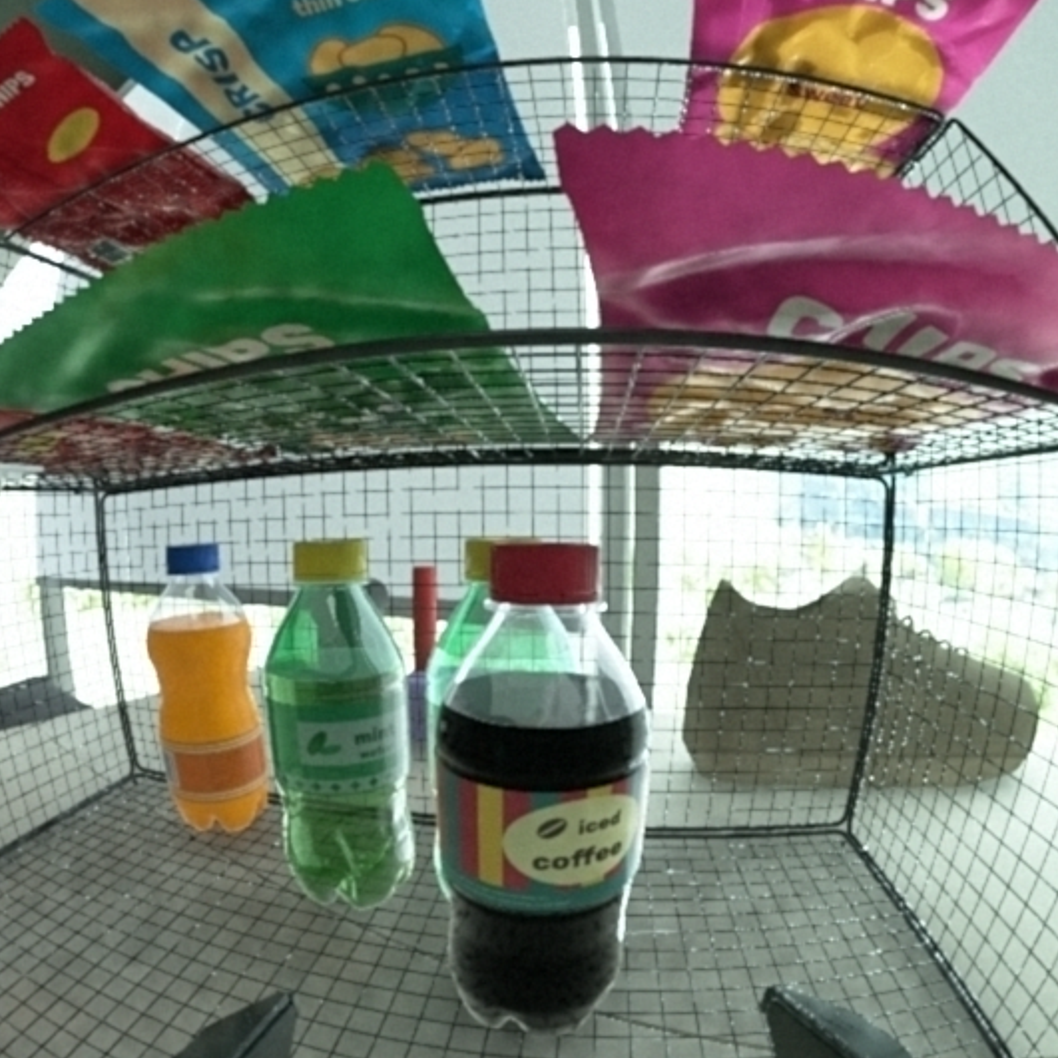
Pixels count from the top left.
Operator: Tell me if the dark drink bottle located at [556, 823] is wider than 13 centimeters. Reply YES or NO.
Robot: NO
Operator: How far back from the lens is the green bottle located at [343, 782]? I need it in cm.
Robot: 21.8
